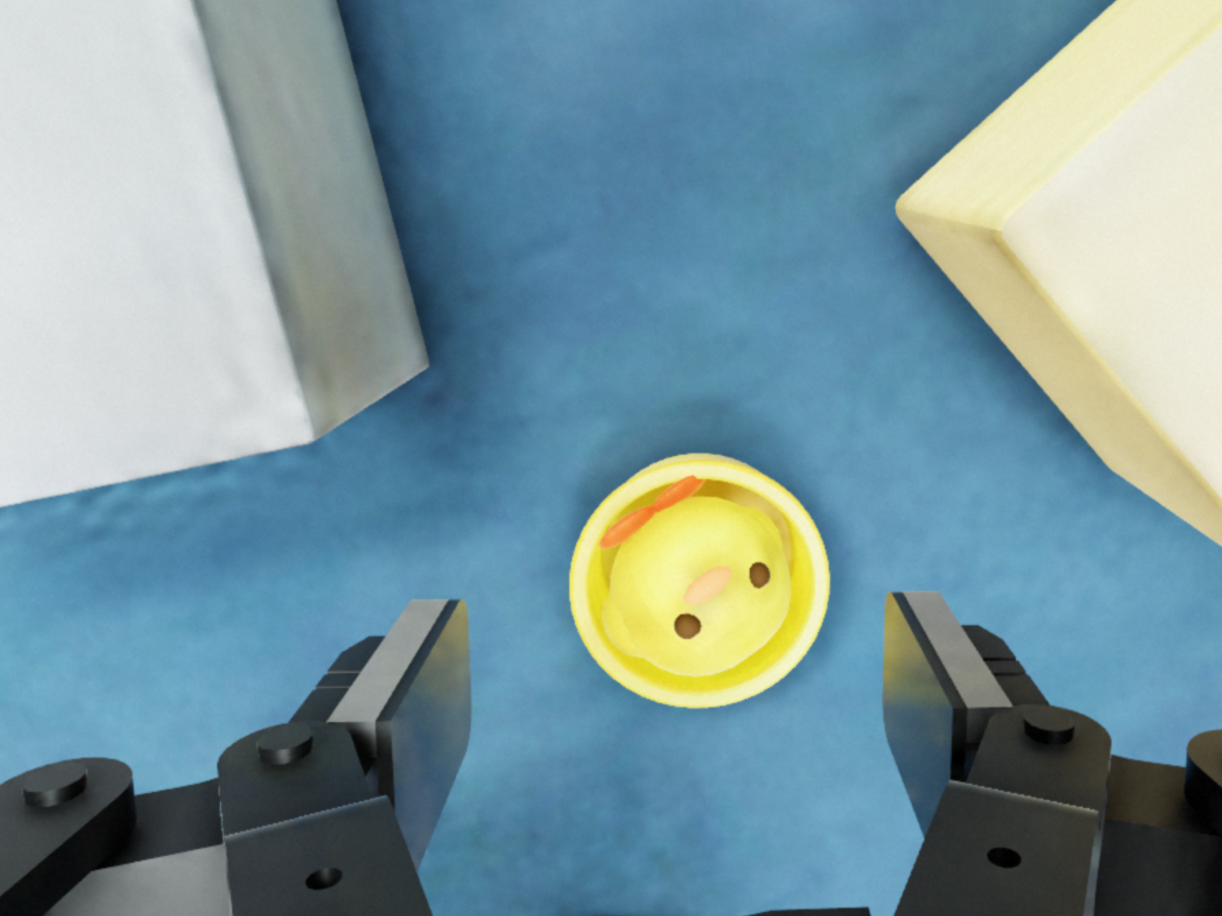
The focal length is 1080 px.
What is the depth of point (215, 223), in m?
0.137
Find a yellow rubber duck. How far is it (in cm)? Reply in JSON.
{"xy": [673, 594], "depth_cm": 18.3}
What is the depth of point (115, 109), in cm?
13.4
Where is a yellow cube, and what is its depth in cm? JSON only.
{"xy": [1215, 318], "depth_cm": 14.1}
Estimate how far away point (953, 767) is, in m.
0.116
